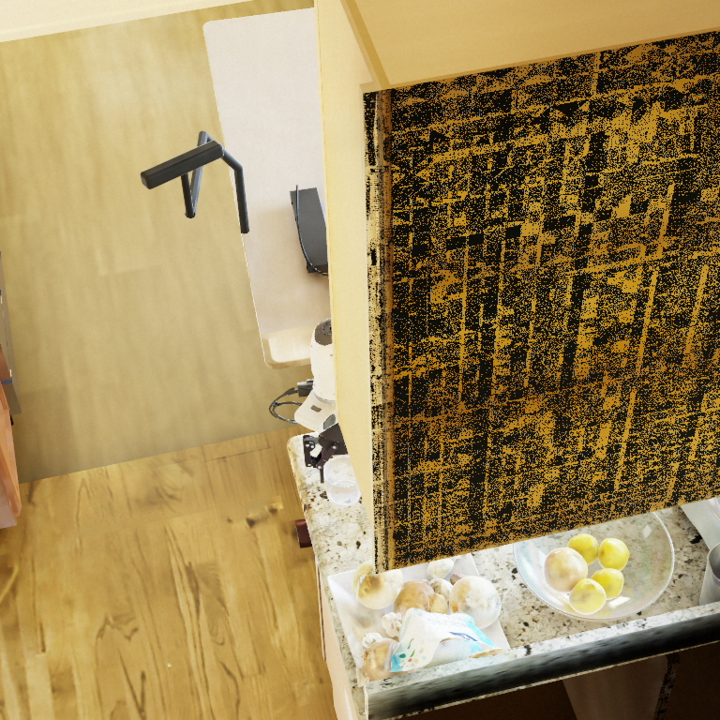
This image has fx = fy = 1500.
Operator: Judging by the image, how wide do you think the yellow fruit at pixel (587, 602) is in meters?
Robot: 0.06
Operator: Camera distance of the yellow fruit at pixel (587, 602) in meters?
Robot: 2.66
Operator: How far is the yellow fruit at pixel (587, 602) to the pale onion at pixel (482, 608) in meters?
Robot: 0.19
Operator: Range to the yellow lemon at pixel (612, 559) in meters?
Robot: 2.73
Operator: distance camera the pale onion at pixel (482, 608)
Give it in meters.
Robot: 2.64
